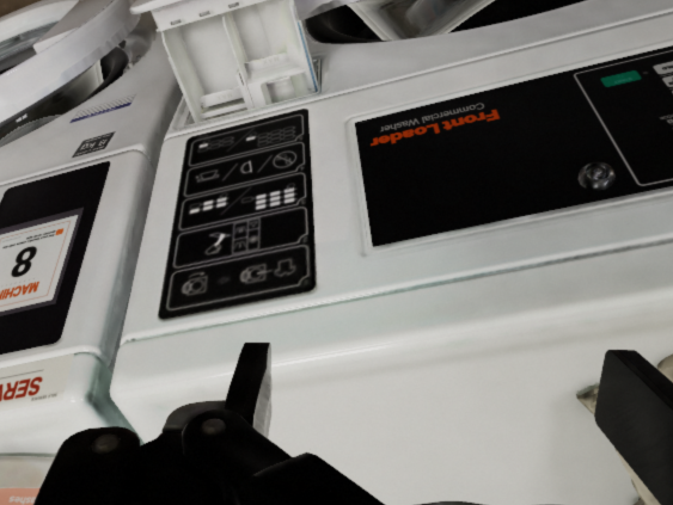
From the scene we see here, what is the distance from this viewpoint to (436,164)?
0.426 metres

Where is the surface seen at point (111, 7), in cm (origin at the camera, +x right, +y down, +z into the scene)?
(-27.3, -29.7, 73.1)

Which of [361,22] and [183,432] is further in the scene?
[361,22]

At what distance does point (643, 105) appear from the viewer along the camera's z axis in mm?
417

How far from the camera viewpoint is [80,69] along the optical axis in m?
0.686

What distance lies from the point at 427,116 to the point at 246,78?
18.0 centimetres

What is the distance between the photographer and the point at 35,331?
1.357 feet

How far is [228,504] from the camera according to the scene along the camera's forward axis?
11.1 centimetres

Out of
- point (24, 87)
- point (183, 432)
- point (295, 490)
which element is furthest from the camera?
point (24, 87)

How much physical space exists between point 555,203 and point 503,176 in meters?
0.040

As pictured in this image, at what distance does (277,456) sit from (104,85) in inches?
30.61

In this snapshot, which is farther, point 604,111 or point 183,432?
point 604,111

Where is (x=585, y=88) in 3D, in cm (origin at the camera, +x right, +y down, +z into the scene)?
(17.5, -11.5, 44.2)

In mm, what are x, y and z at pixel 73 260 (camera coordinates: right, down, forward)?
(-202, 6, 454)

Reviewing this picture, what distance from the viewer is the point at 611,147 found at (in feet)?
1.308

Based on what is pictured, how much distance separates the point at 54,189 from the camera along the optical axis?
1.725 feet

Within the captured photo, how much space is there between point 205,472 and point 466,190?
0.328 m

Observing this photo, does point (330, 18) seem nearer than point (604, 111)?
No

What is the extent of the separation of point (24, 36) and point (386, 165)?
820 millimetres

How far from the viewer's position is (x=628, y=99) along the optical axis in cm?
42.4

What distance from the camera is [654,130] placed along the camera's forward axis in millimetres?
400

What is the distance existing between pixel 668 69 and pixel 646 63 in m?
0.016

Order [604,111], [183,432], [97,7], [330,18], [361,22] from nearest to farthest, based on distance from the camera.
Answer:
[183,432], [604,111], [97,7], [330,18], [361,22]
